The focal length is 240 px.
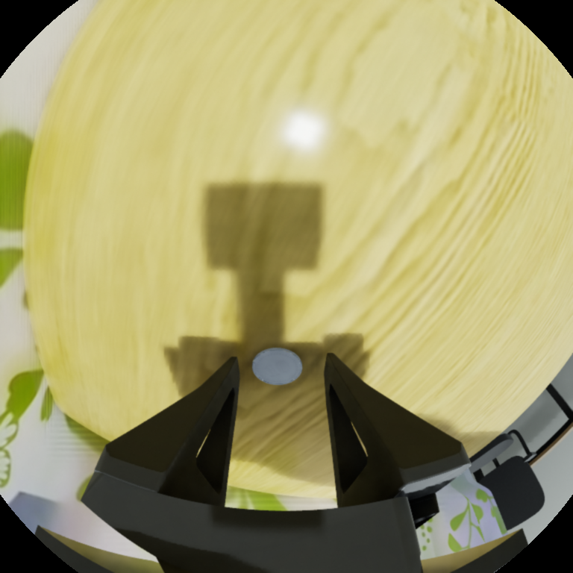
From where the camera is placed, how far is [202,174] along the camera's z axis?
8.2 cm

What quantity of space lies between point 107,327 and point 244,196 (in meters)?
0.107

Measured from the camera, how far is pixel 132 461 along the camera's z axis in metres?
0.036

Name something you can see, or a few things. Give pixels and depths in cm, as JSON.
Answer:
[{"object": "round grey disc", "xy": [271, 366], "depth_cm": 11.9}]

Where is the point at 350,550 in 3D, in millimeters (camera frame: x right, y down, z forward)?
(11, 47, 23)

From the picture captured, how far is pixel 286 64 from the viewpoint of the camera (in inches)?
2.49

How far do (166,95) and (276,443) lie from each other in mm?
218

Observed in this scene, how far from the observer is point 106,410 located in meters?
0.152

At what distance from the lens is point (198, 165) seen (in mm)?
80

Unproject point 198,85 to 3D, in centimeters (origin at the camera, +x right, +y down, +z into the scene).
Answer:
(-3.3, -7.6, 6.6)

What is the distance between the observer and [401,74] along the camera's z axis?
6.3 centimetres

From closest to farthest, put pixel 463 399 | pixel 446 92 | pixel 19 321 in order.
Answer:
pixel 446 92 → pixel 19 321 → pixel 463 399

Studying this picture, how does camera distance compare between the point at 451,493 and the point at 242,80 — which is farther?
the point at 451,493

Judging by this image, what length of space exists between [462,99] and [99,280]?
7.62 inches

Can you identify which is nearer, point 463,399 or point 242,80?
point 242,80

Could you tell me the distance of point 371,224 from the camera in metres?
0.091

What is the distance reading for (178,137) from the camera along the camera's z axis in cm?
7.5

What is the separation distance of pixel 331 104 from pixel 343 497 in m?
0.145
